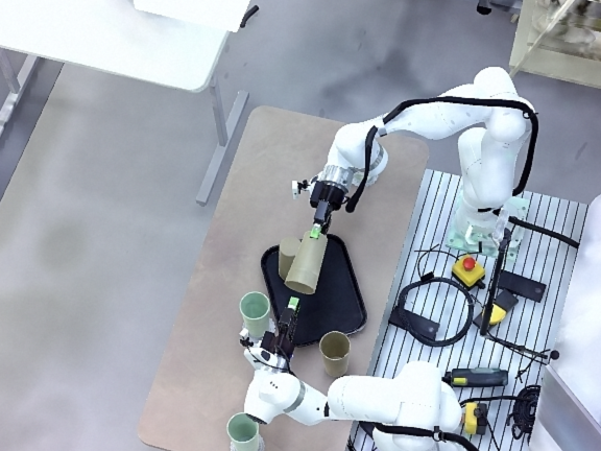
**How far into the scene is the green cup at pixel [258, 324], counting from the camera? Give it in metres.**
roughly 3.83 metres

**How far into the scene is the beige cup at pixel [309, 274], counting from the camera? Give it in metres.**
roughly 3.62 metres

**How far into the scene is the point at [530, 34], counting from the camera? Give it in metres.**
roughly 5.03 metres

